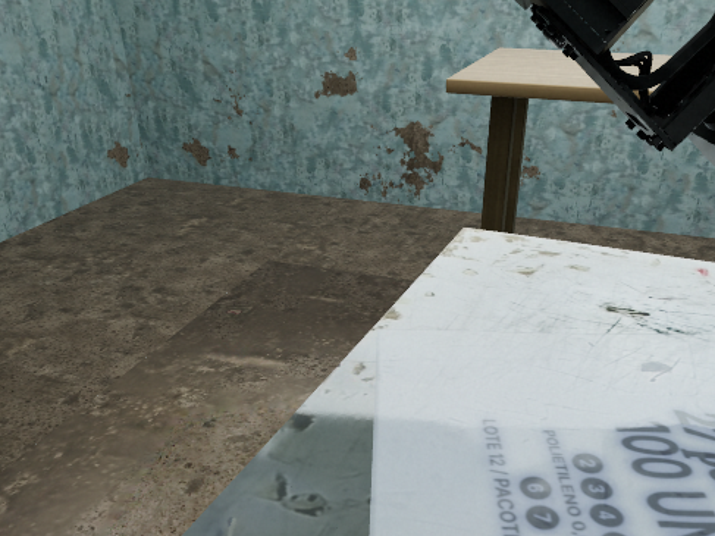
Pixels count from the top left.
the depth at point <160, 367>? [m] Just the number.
1.90
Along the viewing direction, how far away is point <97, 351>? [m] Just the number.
1.99
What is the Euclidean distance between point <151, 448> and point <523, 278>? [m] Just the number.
1.23
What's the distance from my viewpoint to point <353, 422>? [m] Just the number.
0.39
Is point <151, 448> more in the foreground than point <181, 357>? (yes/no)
yes
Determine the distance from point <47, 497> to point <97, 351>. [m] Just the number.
0.63
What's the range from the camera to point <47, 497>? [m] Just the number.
1.41
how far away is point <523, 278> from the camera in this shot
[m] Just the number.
0.58
